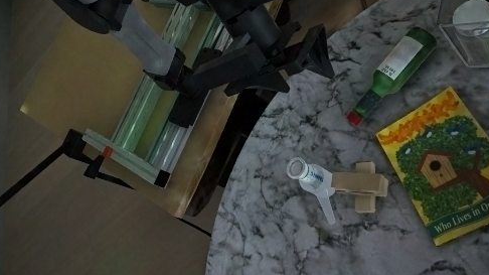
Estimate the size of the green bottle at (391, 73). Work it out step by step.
True size: about 16.3 cm
Opposite edges: (357, 114), (428, 31)
Size in the image = sqrt((428 - 357)^2 + (114 - 31)^2) = 109 px
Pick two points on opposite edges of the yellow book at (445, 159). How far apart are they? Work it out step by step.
True size: about 18.9 cm
Opposite edges: (414, 110), (486, 224)
Size in the image = sqrt((486 - 414)^2 + (224 - 110)^2) = 135 px
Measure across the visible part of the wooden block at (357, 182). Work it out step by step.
True size: about 7.8 cm
Opposite edges: (331, 181), (384, 183)
Size in the image = sqrt((384 - 331)^2 + (183 - 181)^2) = 53 px
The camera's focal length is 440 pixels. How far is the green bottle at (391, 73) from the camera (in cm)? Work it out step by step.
Distance = focal length * true size / size in the image = 440 * 16.3 / 109 = 65.8 cm
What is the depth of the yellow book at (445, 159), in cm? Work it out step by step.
Distance = focal length * true size / size in the image = 440 * 18.9 / 135 = 61.6 cm
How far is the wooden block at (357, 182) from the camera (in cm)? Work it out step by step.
Distance = focal length * true size / size in the image = 440 * 7.8 / 53 = 64.8 cm
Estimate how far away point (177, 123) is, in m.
1.03
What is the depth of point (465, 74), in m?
0.66
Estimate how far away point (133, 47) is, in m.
0.83
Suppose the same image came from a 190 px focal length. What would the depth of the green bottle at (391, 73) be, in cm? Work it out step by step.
Distance = focal length * true size / size in the image = 190 * 16.3 / 109 = 28.4 cm
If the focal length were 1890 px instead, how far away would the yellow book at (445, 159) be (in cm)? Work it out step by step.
Distance = focal length * true size / size in the image = 1890 * 18.9 / 135 = 264.6 cm
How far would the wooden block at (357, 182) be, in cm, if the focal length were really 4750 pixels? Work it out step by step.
Distance = focal length * true size / size in the image = 4750 * 7.8 / 53 = 699.1 cm
